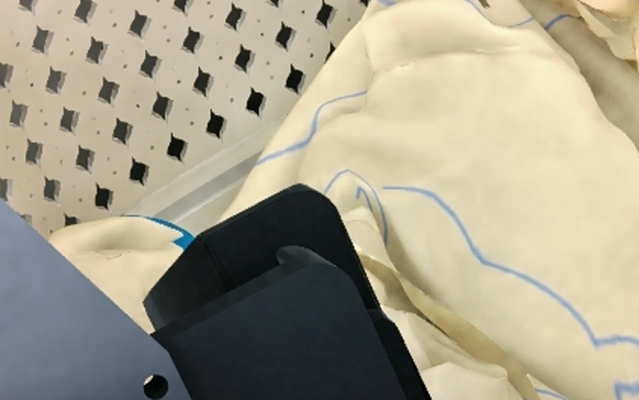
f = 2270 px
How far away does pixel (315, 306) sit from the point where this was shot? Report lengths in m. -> 0.309
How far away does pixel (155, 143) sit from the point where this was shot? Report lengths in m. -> 0.587
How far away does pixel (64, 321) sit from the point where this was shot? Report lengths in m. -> 0.295
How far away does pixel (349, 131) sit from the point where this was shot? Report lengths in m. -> 0.519
